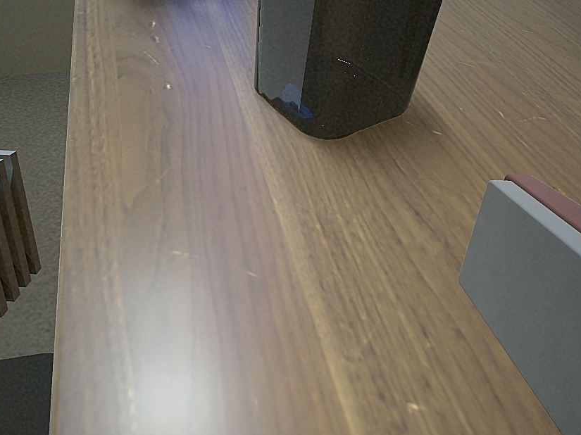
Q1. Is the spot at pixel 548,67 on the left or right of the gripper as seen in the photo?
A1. right

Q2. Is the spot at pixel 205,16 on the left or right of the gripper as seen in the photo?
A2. left

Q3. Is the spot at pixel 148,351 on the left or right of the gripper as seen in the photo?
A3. left

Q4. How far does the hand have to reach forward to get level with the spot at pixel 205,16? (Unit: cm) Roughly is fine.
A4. 37 centimetres

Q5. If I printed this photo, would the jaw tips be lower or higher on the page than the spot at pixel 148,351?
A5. higher

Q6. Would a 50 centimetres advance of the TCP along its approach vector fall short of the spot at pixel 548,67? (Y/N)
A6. N

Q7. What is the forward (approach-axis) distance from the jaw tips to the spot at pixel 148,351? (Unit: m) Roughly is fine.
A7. 0.08 metres

